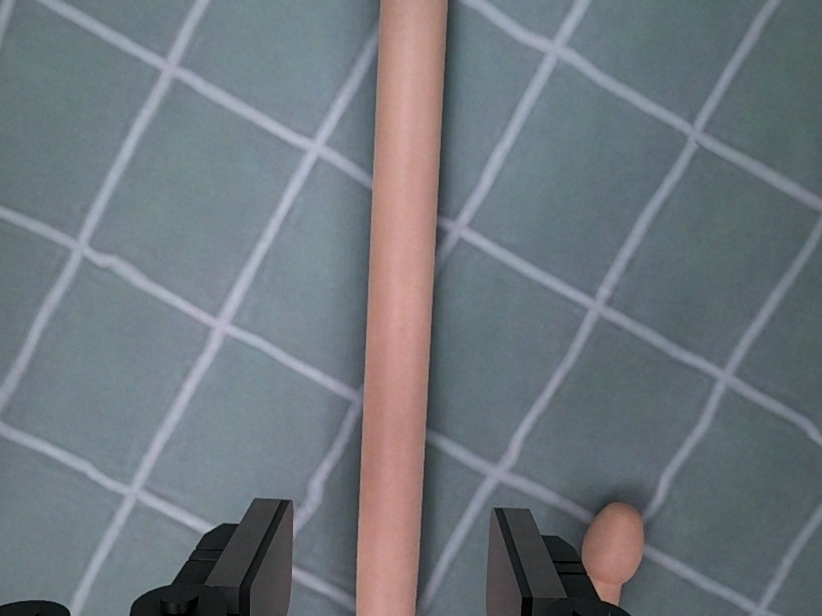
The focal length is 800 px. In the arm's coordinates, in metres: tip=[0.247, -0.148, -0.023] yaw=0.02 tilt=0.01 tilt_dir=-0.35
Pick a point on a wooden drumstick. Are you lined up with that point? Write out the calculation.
Wooden drumstick: pixel (403, 277)
Going straight down, the gripper lands at: (393, 485)
Offset right in the image ≈ 0.001 m
Offset up in the image ≈ 0.048 m
Image right, in the arm's axes = (cos(yaw), sin(yaw)) = (cos(0.02), sin(0.02)) = (1.000, 0.020)
Image up, in the arm's axes = (-sin(yaw), cos(yaw)) = (-0.020, 1.000)
Move = offset right × image right + offset up × image up = 0.001 × (1.000, 0.020) + 0.048 × (-0.020, 1.000) = (0.000, 0.048) m
Goal = tip + move = (0.247, -0.148) + (0.000, 0.048) = (0.247, -0.100) m
Distance to move = √(0.000² + 0.048²) = 0.048 m
Lined up (within 0.02 m)? 0.048 ≥ 0.02, so no
